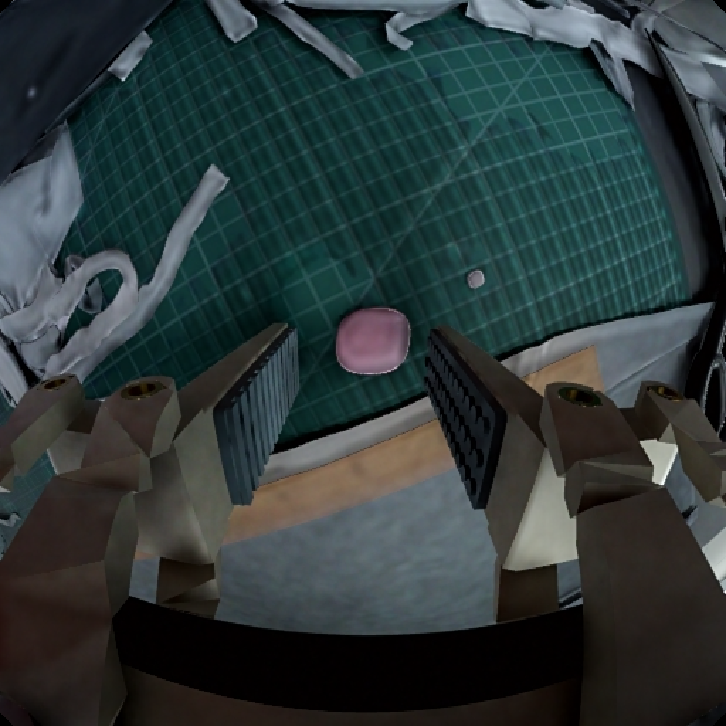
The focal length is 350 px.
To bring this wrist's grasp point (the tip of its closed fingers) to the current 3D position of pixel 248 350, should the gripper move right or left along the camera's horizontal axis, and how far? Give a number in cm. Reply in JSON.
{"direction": "left", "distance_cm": 2.4}

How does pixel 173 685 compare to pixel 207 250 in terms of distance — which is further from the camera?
pixel 207 250

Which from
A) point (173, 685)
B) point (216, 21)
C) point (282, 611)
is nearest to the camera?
point (173, 685)

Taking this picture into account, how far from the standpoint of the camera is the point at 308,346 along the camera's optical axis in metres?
0.12

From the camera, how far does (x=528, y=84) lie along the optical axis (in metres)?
0.09

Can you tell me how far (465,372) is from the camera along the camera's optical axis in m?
0.06

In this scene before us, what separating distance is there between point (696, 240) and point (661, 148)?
4.8 centimetres

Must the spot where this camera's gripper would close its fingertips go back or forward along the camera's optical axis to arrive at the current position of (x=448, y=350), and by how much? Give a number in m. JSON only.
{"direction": "back", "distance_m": 0.025}

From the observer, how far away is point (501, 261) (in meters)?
0.11

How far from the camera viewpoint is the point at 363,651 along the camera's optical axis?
0.01m

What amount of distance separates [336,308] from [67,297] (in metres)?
0.11

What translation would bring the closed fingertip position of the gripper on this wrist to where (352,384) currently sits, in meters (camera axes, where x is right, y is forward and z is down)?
(-0.003, 0.021, 0.009)

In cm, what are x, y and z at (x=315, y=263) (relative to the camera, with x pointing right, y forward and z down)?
(-1.6, 11.2, -3.3)

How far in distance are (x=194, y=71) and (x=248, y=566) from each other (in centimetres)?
21.9

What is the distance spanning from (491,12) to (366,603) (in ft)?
0.88

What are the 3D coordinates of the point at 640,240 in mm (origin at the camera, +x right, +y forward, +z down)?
(116, 106, -51)

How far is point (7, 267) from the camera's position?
90 millimetres

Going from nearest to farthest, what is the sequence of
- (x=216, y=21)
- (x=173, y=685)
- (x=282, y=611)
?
(x=173, y=685) < (x=216, y=21) < (x=282, y=611)

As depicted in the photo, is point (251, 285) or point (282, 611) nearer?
point (251, 285)

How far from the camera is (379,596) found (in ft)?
0.46

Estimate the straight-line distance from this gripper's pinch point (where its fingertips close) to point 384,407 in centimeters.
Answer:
3.0

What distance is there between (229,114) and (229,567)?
0.654 feet

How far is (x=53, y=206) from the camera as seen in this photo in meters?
0.10

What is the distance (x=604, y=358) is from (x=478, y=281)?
0.07 metres

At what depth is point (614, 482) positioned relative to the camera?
0.072 feet

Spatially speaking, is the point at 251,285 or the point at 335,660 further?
the point at 251,285

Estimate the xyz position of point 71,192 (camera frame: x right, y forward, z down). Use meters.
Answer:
(-0.124, 0.098, -0.073)
